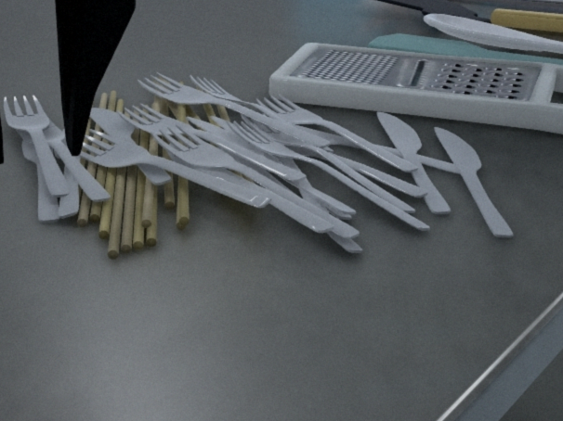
[request] I want to know how far the white fork @ <385, 156> is from the camera. In cm, please. A rough figure will do. Write numbers in words.
[reply] Sixty-one centimetres
[request] What's the depth of the white spoon @ <453, 24> in this frame? In cm, please. A rough figure will do. Write numbers in words.
[reply] Ninety-one centimetres
[request] Using depth, how far is the spot at pixel <70, 23> from the white knife @ <464, 153>? In cm, please. A rough figure will do. Write numbers in words.
[reply] Thirty centimetres
[request] Estimate how far from the lens the white knife @ <464, 153> is. In cm, please. A rough figure will do. Write numbers in words.
[reply] Sixty-two centimetres
